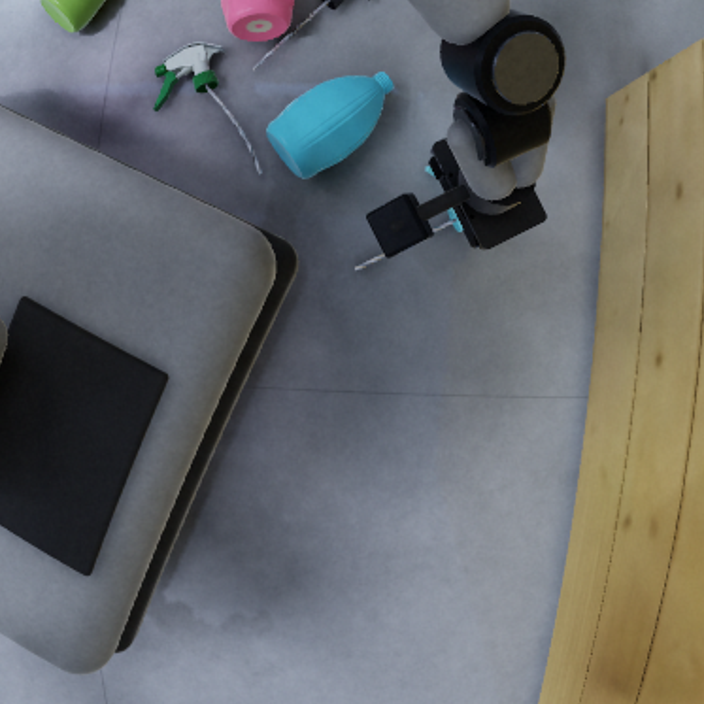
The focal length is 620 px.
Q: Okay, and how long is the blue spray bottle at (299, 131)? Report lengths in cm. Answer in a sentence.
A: I'd put the blue spray bottle at (299, 131) at 14.6cm.
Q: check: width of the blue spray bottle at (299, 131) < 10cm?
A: yes
